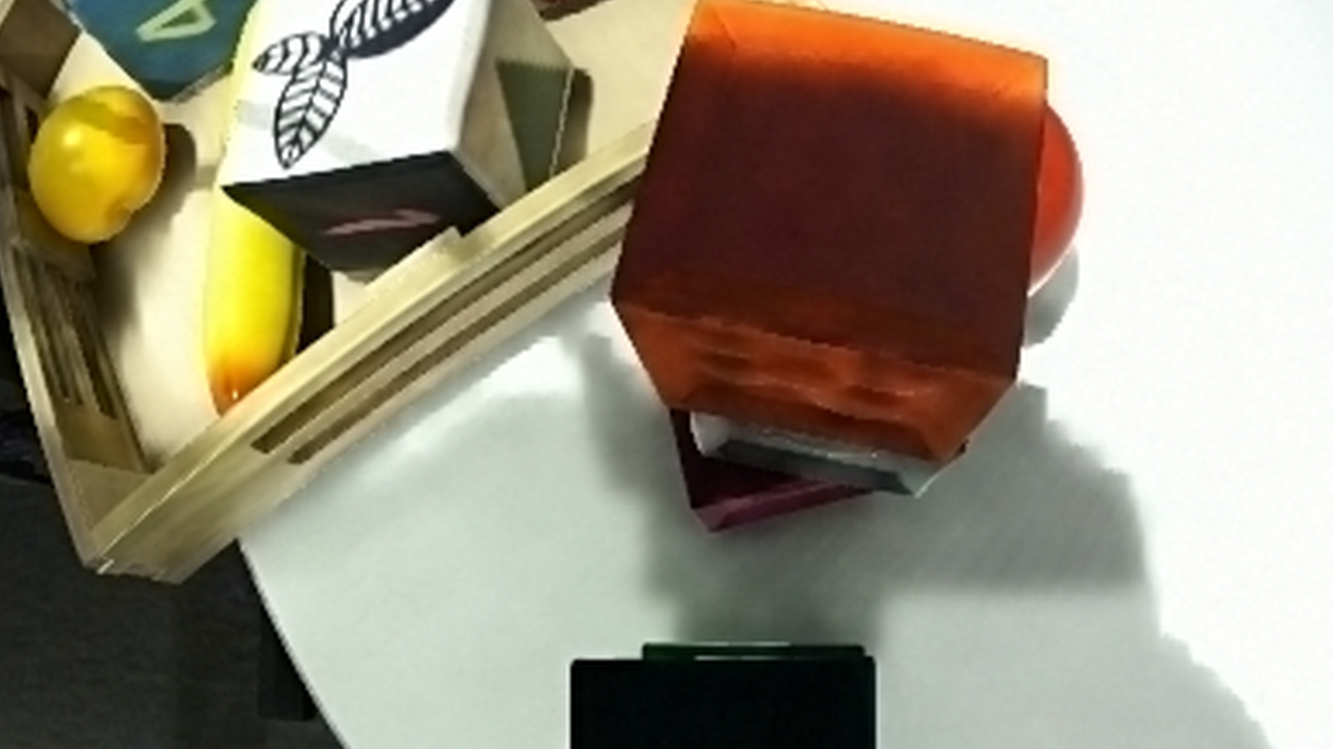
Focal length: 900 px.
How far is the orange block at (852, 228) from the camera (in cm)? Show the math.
Real span ≈ 5.4 cm
Edge pixels: (639, 185), (1030, 265)
Apparent span = √((1030 - 639)² + (265 - 185)²) = 399 px
Depth = focal length × real span / apparent span = 900 × 5.4 / 399 = 12.2 cm
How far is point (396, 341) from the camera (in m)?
0.248
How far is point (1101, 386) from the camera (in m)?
0.277
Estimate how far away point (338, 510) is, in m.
0.275
